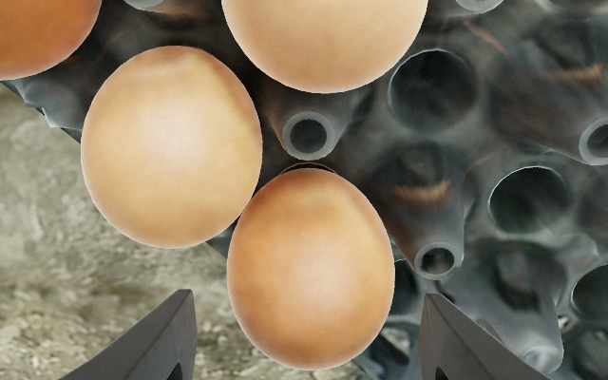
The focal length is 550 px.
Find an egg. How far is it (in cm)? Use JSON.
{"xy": [320, 295], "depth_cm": 11.0}
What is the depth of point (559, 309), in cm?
17.1
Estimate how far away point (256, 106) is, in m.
0.139
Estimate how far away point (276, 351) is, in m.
0.115
